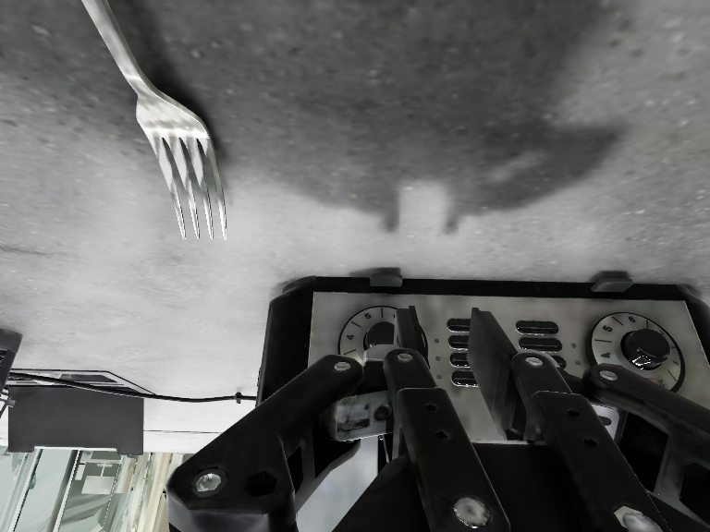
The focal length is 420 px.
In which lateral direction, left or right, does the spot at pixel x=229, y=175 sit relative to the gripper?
Left
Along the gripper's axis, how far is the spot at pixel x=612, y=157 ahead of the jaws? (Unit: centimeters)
2.3 cm
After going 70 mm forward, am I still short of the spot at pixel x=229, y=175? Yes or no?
No
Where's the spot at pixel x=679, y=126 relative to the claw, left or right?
Right
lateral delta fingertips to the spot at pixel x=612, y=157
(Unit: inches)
2.7 in to the right
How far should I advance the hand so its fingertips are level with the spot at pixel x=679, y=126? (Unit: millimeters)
12 mm
